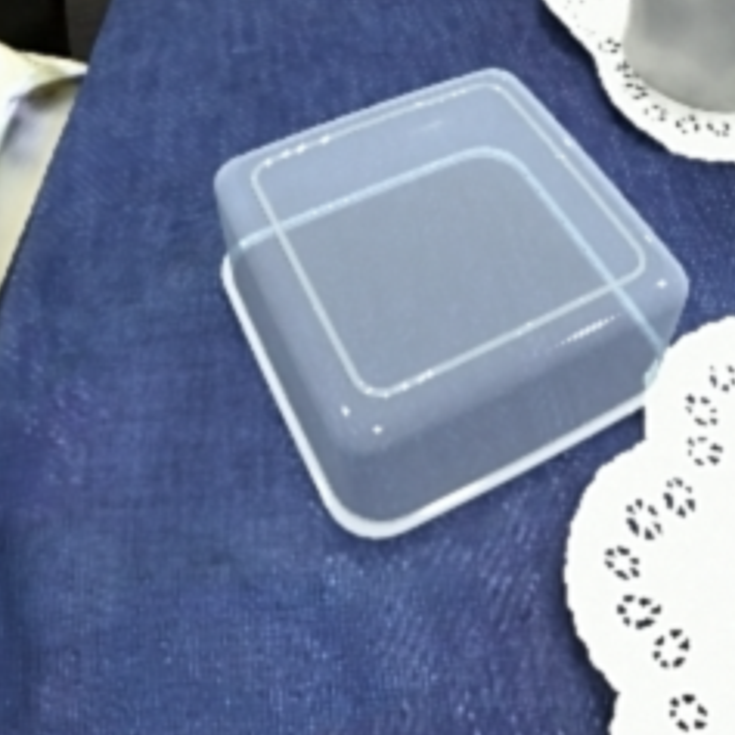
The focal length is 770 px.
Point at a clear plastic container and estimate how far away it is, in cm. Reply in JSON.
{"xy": [441, 212], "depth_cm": 23.3}
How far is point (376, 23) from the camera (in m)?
0.381
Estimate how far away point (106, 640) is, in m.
0.211
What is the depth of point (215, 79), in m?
0.353
